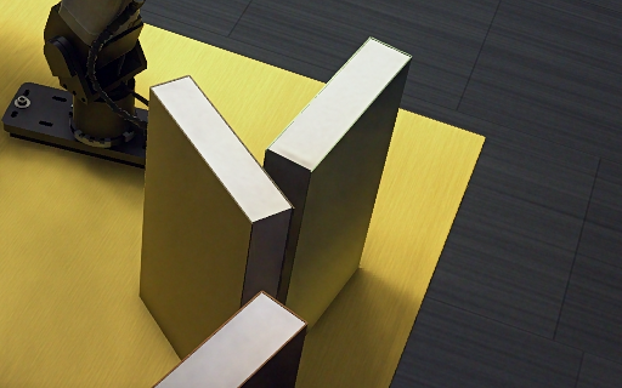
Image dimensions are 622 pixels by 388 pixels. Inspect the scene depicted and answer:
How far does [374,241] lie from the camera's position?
1.274 meters

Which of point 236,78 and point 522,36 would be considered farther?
point 522,36

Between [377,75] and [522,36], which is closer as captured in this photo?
[377,75]

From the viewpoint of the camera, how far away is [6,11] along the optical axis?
57.00 inches

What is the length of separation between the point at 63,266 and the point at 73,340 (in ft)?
0.289

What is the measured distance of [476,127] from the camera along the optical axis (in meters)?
2.544

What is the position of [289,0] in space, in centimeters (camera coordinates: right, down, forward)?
(-4.6, -42.2, 275.4)

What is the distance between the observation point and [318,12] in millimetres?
2737

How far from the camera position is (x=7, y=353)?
3.692 ft

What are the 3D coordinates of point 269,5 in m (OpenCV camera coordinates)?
(-0.090, -0.408, 2.733)

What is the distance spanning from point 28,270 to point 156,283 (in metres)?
0.140

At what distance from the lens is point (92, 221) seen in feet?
4.085

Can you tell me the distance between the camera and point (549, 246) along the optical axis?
2341 millimetres

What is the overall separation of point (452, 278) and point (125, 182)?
3.537 feet

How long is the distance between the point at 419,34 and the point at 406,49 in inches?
2.47

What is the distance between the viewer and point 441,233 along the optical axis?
1.293 m

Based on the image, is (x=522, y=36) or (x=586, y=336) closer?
(x=586, y=336)

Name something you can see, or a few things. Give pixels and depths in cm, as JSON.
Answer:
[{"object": "book", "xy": [197, 220], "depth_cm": 99.9}]
